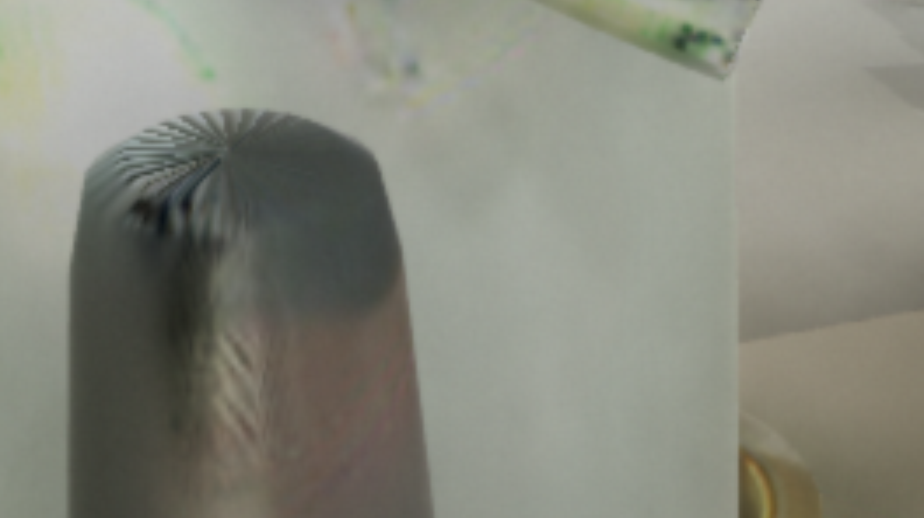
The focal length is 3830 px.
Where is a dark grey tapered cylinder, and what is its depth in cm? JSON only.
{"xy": [253, 295], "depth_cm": 35.4}
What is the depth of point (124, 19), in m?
0.410
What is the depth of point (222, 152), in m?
0.365
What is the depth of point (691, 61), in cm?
38.9
